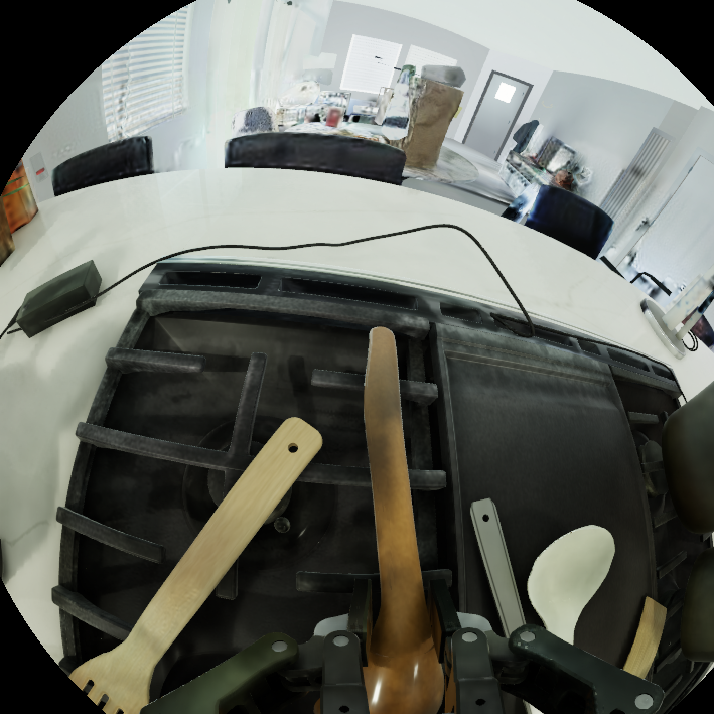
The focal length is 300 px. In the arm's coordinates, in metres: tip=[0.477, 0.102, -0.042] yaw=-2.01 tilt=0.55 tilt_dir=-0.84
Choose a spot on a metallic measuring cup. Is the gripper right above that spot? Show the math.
Metallic measuring cup: at (502, 585)
Where the gripper would land: (389, 588)
Error right in the image ~ 0.069 m
Error up in the image ~ -0.006 m
Image right, in the arm's axes = (cos(yaw), sin(yaw)) = (cos(-2.01), sin(-2.01)) = (-0.425, -0.905)
Image up, in the arm's axes = (-sin(yaw), cos(yaw)) = (0.905, -0.425)
Move = error right * image right + error up * image up = 0.069 * (-0.425, -0.905) + (-0.006) * (0.905, -0.425) = (-0.035, -0.060) m
New position = tip + move = (0.477, 0.102) + (-0.035, -0.060) = (0.442, 0.042) m
Length of the move = sqrt((-0.035)**2 + (-0.060)**2) = 0.069 m
Lined up (within 0.02 m)? 0.069 >= 0.02, so no
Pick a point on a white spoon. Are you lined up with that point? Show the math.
White spoon: at (588, 559)
Where the gripper would land: (389, 588)
Error right in the image ~ 0.145 m
Error up in the image ~ -0.004 m
Image right, in the arm's axes = (cos(yaw), sin(yaw)) = (cos(-2.01), sin(-2.01)) = (-0.425, -0.905)
Image up, in the arm's axes = (-sin(yaw), cos(yaw)) = (0.905, -0.425)
Move = error right * image right + error up * image up = 0.145 * (-0.425, -0.905) + (-0.004) * (0.905, -0.425) = (-0.065, -0.130) m
New position = tip + move = (0.477, 0.102) + (-0.065, -0.130) = (0.412, -0.028) m
Length of the move = sqrt((-0.065)**2 + (-0.130)**2) = 0.145 m
Lined up (within 0.02 m)? 0.145 >= 0.02, so no
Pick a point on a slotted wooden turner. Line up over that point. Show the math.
Slotted wooden turner: at (229, 517)
Where the gripper would land: (389, 588)
Error right in the image ~ -0.085 m
Error up in the image ~ 0.032 m
Image right, in the arm's axes = (cos(yaw), sin(yaw)) = (cos(-2.01), sin(-2.01)) = (-0.425, -0.905)
Image up, in the arm's axes = (-sin(yaw), cos(yaw)) = (0.905, -0.425)
Move = error right * image right + error up * image up = -0.085 * (-0.425, -0.905) + 0.032 * (0.905, -0.425) = (0.065, 0.063) m
New position = tip + move = (0.477, 0.102) + (0.065, 0.063) = (0.542, 0.165) m
Length of the move = sqrt(0.065**2 + 0.063**2) = 0.091 m
Lined up already (within 0.02 m)? 0.091 >= 0.02, so no
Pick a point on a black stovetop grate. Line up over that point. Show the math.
Black stovetop grate: at (178, 302)
Where the gripper would land: (389, 588)
Error right in the image ~ -0.171 m
Error up in the image ~ 0.179 m
Image right, in the arm's axes = (cos(yaw), sin(yaw)) = (cos(-2.01), sin(-2.01)) = (-0.425, -0.905)
Image up, in the arm's axes = (-sin(yaw), cos(yaw)) = (0.905, -0.425)
Move = error right * image right + error up * image up = -0.171 * (-0.425, -0.905) + 0.179 * (0.905, -0.425) = (0.235, 0.079) m
New position = tip + move = (0.477, 0.102) + (0.235, 0.079) = (0.712, 0.181) m
Length of the move = sqrt(0.235**2 + 0.079**2) = 0.248 m
Lined up already (within 0.02 m)? 0.248 >= 0.02, so no
